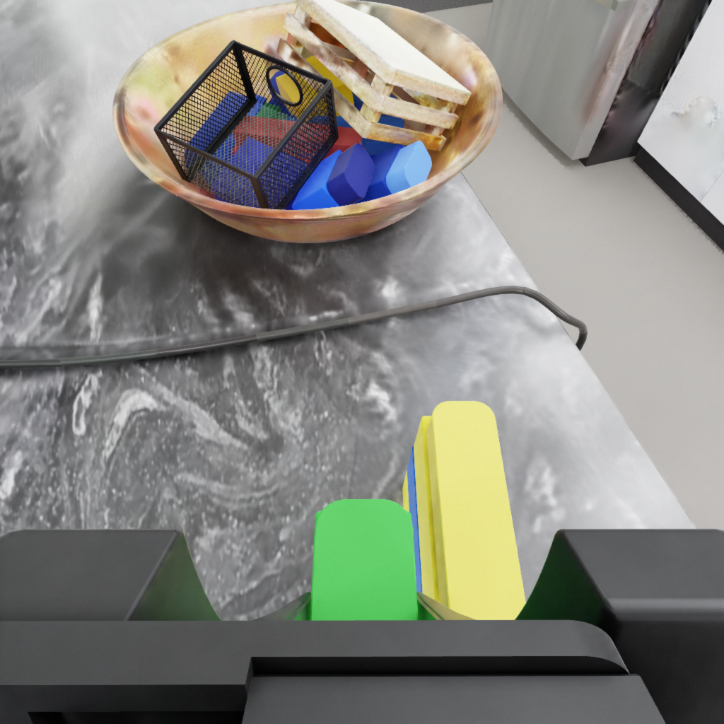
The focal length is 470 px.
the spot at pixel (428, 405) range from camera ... 36.1 cm
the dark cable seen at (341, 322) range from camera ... 39.5 cm
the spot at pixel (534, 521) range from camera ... 31.6 cm
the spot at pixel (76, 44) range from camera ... 65.9 cm
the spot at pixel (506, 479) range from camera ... 33.1 cm
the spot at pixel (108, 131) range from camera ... 55.0 cm
